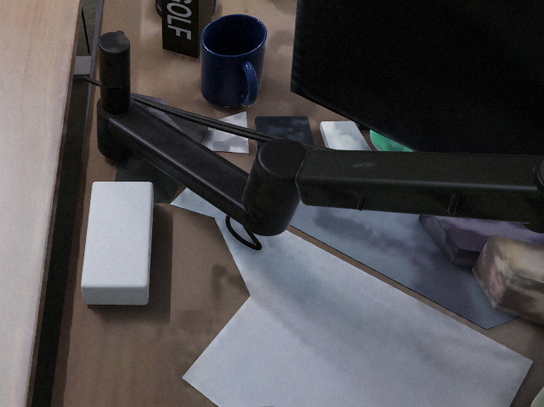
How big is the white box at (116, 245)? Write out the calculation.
Real size ≈ 14.5 cm
Endpoints: (114, 304), (120, 181)
Apparent size = √((120 - 114)² + (304 - 181)²) = 123 px
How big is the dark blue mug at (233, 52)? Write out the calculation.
Real size ≈ 11.9 cm
Endpoints: (233, 14), (233, 106)
Apparent size = 106 - 14 = 92 px
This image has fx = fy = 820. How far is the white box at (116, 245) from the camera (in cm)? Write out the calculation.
Distance = focal length × real size / apparent size = 820 × 14.5 / 123 = 96.7 cm
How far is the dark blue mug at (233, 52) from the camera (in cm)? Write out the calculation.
Distance = focal length × real size / apparent size = 820 × 11.9 / 92 = 106.1 cm
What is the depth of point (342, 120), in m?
1.06
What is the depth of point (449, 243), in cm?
90.6
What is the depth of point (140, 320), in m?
0.89
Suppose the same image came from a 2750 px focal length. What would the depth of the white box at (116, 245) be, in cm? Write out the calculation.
Distance = focal length × real size / apparent size = 2750 × 14.5 / 123 = 324.2 cm
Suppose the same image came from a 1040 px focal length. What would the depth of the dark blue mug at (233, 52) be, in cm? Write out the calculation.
Distance = focal length × real size / apparent size = 1040 × 11.9 / 92 = 134.5 cm
